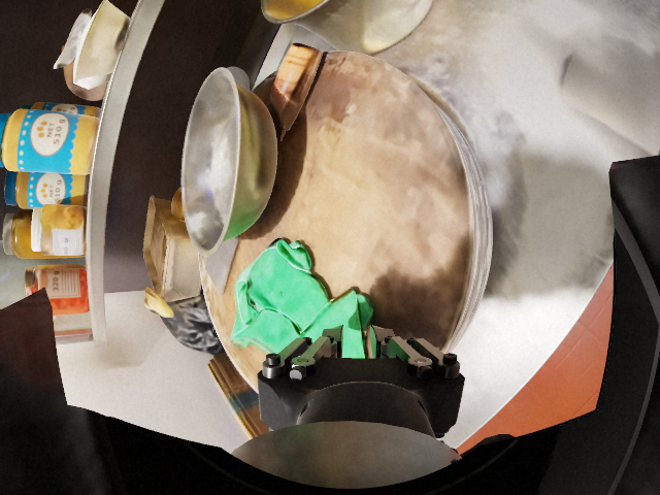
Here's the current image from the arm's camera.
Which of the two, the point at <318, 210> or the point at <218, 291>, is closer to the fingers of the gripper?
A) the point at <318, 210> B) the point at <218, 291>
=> A
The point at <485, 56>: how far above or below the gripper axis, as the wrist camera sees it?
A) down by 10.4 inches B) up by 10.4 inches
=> B
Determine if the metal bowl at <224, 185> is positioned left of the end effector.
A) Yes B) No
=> A
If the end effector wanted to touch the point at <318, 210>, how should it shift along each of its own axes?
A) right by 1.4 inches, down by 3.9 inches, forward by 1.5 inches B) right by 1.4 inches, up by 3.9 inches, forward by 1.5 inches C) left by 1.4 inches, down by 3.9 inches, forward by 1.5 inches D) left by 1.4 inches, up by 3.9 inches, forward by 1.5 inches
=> D
